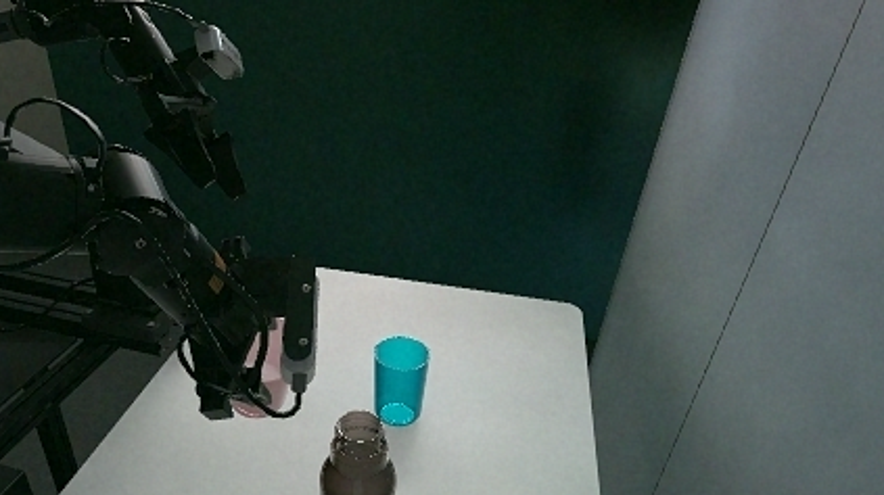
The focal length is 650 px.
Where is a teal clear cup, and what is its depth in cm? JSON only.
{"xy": [406, 356], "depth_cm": 84.8}
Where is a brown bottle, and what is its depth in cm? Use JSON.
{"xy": [352, 462], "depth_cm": 51.4}
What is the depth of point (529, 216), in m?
2.160
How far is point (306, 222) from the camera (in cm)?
241.7
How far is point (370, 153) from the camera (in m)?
2.204
